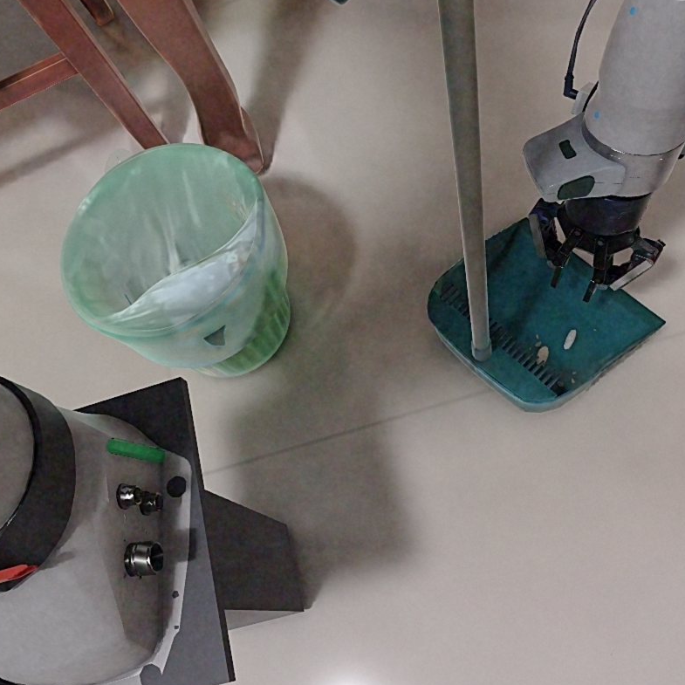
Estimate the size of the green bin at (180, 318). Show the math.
Actual span ≈ 29.1 cm
Edges: (84, 198), (290, 312)
Span in the image = √((290 - 84)² + (312 - 198)²) = 235 px
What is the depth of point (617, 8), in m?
0.998
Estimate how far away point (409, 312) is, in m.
0.939
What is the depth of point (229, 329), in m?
0.777
